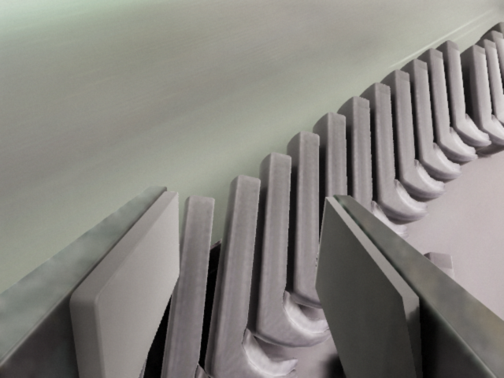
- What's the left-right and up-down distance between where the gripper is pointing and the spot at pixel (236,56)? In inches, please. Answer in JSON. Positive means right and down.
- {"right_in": -0.6, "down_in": -3.4}
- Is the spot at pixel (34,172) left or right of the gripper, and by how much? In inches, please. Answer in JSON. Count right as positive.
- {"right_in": -7.6}
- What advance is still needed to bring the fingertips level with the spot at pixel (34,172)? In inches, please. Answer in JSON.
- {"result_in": 7.8}
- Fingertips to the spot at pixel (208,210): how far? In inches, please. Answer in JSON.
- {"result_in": 2.8}
